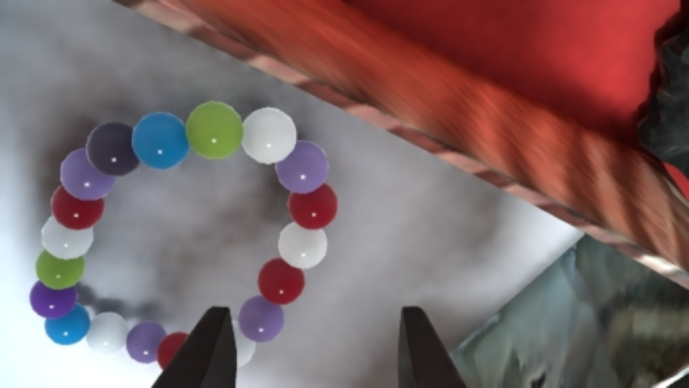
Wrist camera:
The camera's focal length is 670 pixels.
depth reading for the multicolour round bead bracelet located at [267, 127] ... 11.3 centimetres.
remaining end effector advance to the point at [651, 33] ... 3.6 centimetres.
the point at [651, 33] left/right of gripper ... Right.
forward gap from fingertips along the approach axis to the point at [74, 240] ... 2.5 centimetres.
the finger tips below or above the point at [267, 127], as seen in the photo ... Below.
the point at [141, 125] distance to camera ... 11.1 centimetres.
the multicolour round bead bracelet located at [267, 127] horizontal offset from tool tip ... Left: 0.8 centimetres.
